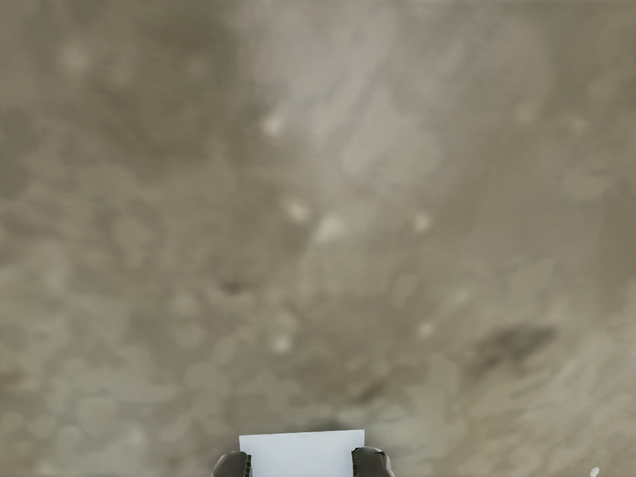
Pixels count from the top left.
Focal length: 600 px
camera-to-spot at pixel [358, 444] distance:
0.095 metres.
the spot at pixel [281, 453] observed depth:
0.096 metres.
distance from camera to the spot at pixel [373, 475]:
0.088 metres.
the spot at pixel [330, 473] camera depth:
0.097 metres.
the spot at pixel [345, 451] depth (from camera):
0.096 metres.
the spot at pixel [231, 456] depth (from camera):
0.092 metres.
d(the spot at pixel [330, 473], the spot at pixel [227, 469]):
0.018 metres.
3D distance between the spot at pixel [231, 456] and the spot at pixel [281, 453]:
0.008 metres.
